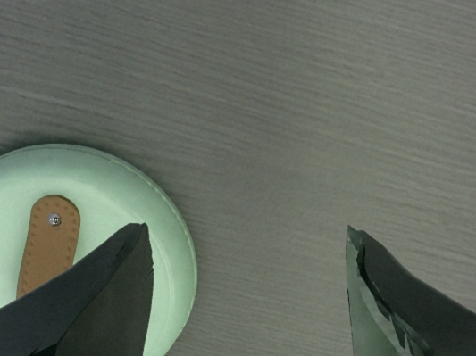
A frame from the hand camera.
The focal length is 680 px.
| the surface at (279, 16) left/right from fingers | Right 1 cm. |
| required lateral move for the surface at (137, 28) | Left. |
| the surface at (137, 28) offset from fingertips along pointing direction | 13 cm. |
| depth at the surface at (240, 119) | 27 cm. |
